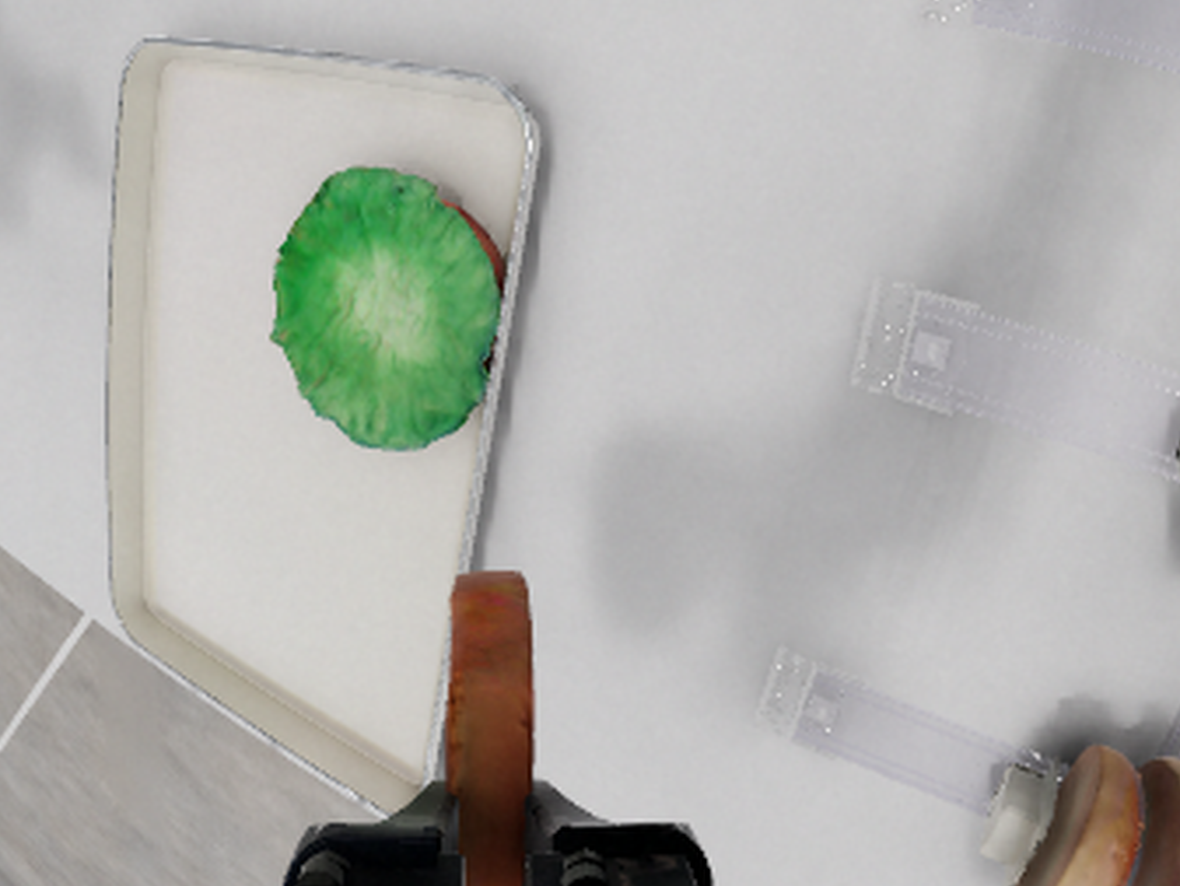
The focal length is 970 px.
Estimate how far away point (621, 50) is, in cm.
33.4
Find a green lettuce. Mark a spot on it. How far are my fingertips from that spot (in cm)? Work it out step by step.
Where the fingertips would meet: pixel (490, 827), depth: about 19.5 cm
Green lettuce: pixel (404, 327), depth: about 39.3 cm
Ahead = object depth - fingertip depth = 39.3 - 19.5 = 19.8 cm
Right of the fingertips: about -3.3 cm
Down from the fingertips: about -13.2 cm
Distance = sqrt(ahead^2 + right^2 + down^2) = sqrt(19.8^2 + (-3.3)^2 + (-13.2)^2) = 24.0 cm
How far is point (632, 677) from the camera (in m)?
0.407
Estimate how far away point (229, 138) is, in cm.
45.2
